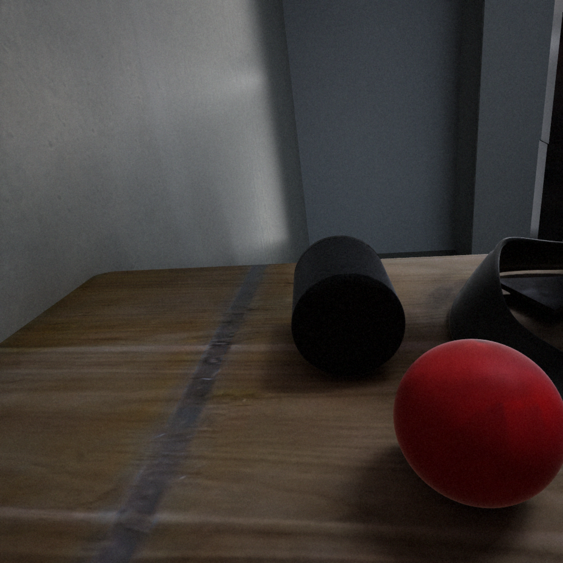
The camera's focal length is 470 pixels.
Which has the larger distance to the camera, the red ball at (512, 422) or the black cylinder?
black cylinder
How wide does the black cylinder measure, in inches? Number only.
3
